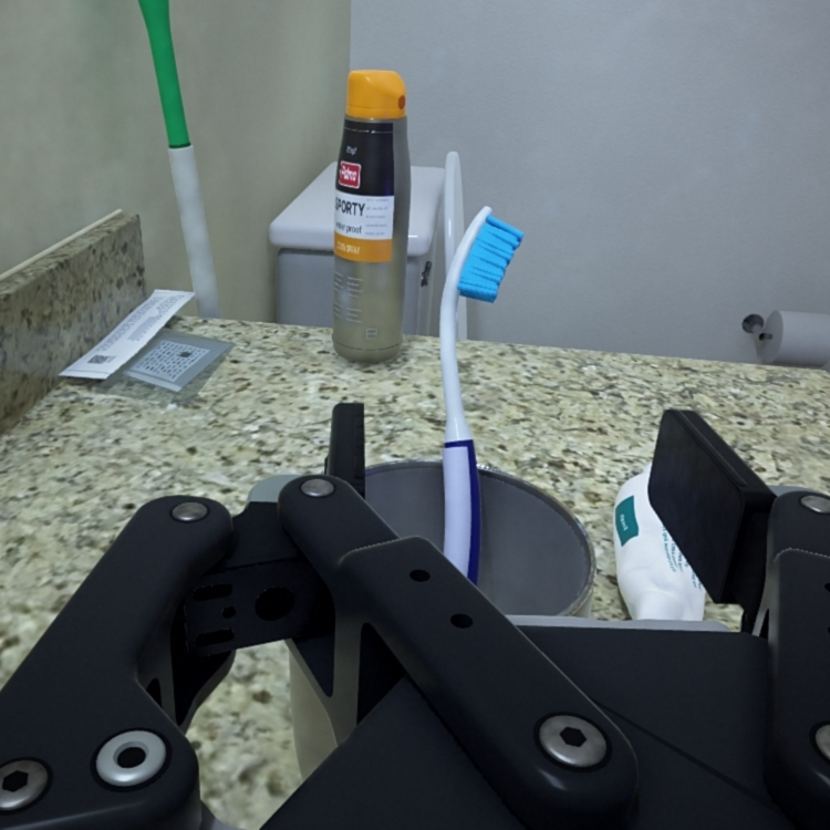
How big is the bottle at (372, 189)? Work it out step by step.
Actual size ≈ 19.4 cm
Endpoints: (364, 362), (378, 71)
Apparent size = √((378 - 364)² + (362 - 71)²) = 291 px
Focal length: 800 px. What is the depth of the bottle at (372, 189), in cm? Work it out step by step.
Distance = focal length · actual size / apparent size = 800 · 19.4 / 291 = 53.3 cm
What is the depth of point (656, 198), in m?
1.649
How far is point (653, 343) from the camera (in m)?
1.788
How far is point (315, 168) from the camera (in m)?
1.391
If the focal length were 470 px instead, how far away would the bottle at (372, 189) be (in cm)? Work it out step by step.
Distance = focal length · actual size / apparent size = 470 · 19.4 / 291 = 31.3 cm
